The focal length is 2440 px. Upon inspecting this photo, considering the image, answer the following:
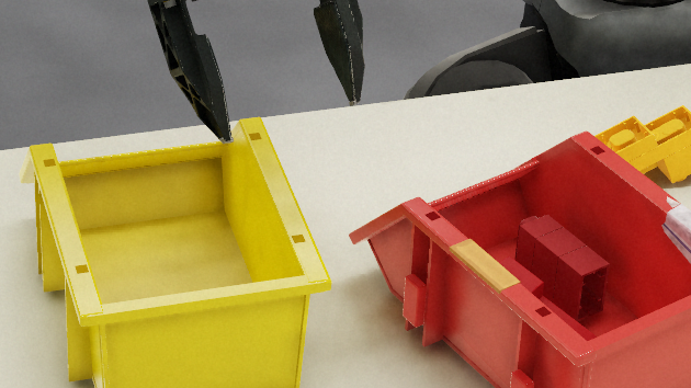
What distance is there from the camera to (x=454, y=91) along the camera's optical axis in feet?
5.226

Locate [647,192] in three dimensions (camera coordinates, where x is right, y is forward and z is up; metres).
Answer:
(0.153, 1.230, 0.001)

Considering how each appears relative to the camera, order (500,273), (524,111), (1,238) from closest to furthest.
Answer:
1. (500,273)
2. (1,238)
3. (524,111)

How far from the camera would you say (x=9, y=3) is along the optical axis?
2.912m

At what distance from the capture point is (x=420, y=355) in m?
1.239

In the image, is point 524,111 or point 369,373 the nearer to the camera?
point 369,373

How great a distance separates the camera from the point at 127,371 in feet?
3.839

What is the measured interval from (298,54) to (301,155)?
1.483 metres

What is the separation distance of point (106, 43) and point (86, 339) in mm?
1680

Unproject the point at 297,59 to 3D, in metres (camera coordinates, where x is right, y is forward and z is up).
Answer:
(-0.056, 2.841, 0.156)

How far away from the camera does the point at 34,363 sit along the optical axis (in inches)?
48.16

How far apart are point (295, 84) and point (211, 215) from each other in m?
1.486

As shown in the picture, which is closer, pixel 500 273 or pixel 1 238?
pixel 500 273

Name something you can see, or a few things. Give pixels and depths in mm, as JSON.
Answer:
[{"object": "red bin", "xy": [657, 368], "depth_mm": 1180}, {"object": "yellow bin", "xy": [203, 240], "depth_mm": 1302}]

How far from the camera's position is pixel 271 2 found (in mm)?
2938

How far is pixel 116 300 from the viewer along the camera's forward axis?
49.55 inches

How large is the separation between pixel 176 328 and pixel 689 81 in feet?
1.398

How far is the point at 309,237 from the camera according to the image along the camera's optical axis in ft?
3.903
